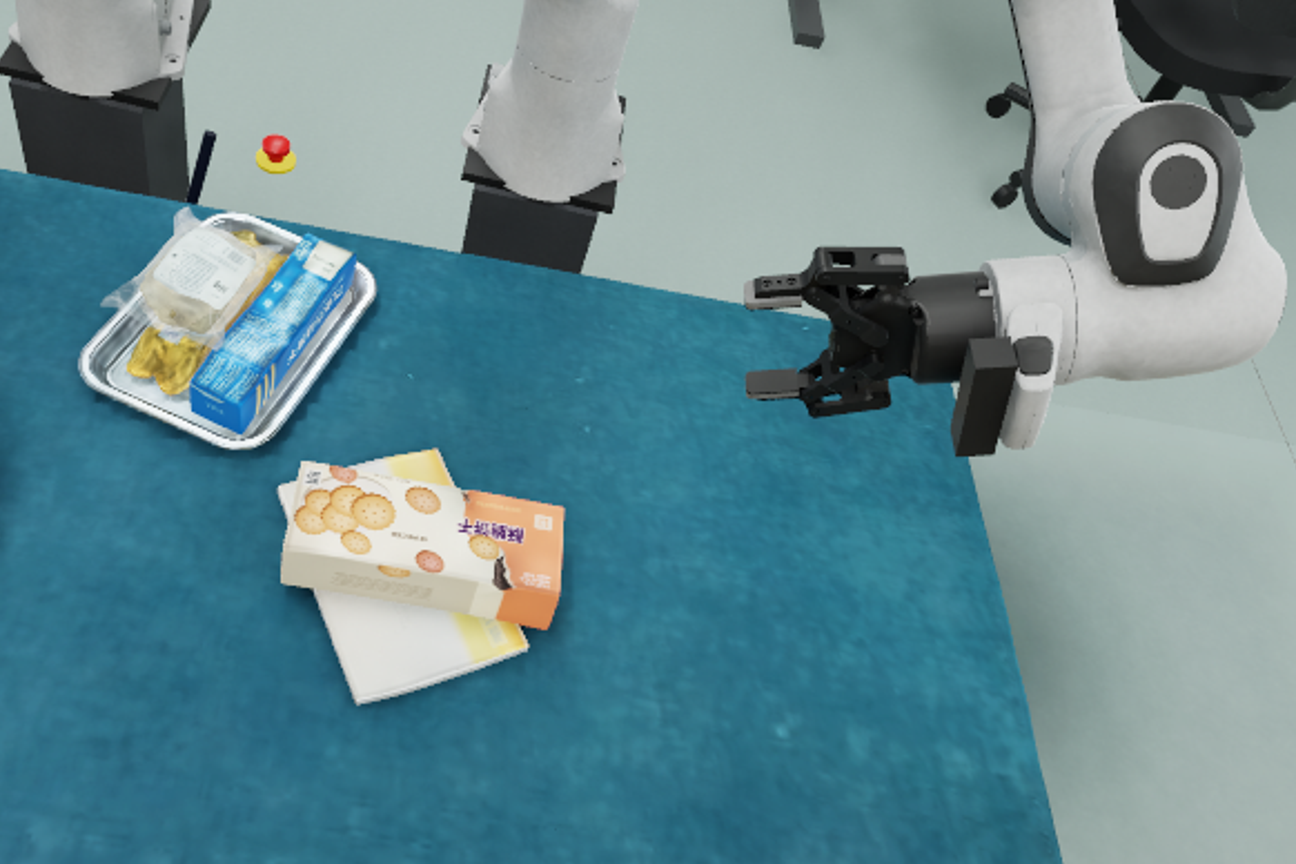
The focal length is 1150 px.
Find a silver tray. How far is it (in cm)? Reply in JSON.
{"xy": [306, 370], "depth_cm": 105.1}
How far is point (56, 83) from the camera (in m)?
1.207
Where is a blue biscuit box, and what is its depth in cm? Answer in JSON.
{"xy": [254, 375], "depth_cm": 98.8}
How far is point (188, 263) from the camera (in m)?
1.008
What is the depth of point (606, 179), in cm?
128.0
